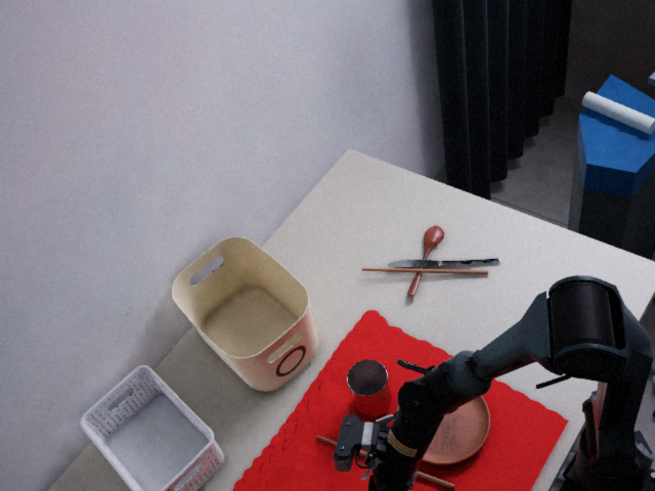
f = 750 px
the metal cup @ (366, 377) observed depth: 1.26m.
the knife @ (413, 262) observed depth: 1.43m.
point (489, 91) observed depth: 2.16m.
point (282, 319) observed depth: 1.41m.
